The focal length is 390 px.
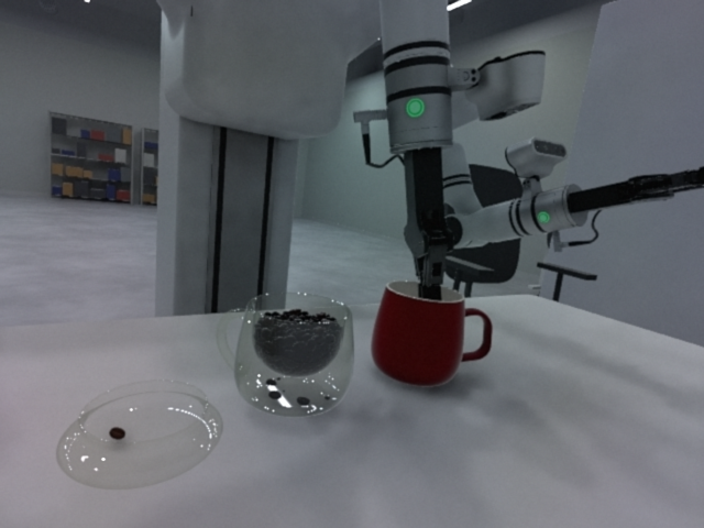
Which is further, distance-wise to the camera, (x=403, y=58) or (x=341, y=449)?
(x=403, y=58)

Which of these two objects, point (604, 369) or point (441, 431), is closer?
point (441, 431)

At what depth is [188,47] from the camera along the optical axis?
0.479 m

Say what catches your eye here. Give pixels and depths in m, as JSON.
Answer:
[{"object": "red cup", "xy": [400, 330], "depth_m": 0.359}, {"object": "clear glass dish", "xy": [184, 440], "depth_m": 0.229}]

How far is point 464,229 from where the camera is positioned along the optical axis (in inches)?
24.48

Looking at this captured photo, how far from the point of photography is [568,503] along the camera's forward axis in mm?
243

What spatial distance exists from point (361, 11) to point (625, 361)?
621 millimetres

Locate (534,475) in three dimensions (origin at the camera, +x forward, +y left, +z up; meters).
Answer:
(0.265, -0.124, -0.144)

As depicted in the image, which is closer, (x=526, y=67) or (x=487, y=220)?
(x=526, y=67)

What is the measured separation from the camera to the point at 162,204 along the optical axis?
714 mm

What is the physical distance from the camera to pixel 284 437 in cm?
27.3

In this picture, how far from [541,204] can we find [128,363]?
513 millimetres

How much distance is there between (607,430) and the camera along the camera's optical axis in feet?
1.100

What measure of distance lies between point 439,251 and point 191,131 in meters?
0.463

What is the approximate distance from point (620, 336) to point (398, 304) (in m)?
0.480

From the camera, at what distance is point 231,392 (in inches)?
12.66

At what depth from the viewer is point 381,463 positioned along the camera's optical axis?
0.258m

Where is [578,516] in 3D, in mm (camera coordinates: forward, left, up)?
(234, -135, -151)
